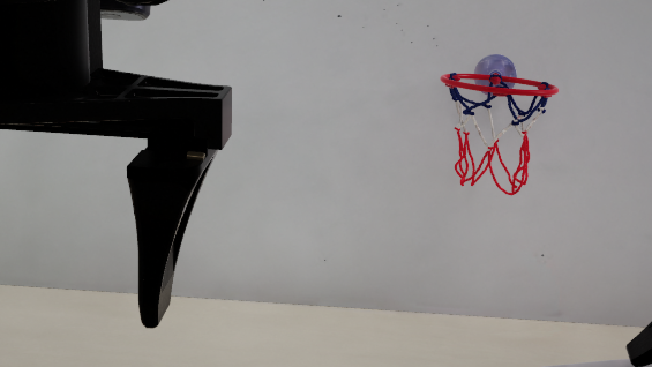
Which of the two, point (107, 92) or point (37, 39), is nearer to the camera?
point (37, 39)

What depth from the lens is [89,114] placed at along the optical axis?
13.41 inches

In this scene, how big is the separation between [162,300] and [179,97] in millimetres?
85

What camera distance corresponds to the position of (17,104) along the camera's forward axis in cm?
33.3

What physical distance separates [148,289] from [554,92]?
548 mm

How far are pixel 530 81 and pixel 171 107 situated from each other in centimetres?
60.3

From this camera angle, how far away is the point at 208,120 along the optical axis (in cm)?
35.0

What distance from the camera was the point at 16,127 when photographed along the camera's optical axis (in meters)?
0.365

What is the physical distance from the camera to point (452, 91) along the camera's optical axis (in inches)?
34.08

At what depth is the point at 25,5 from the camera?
12.91 inches

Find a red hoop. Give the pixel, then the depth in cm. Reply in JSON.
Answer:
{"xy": [487, 82], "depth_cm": 93.1}

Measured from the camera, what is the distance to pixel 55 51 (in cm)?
34.0

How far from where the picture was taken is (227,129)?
36.2cm

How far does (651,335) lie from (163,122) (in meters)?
0.292

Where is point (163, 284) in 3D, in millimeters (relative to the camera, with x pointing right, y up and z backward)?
(-63, -39, -378)

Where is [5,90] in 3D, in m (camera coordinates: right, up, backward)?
(-0.112, 0.032, -0.335)
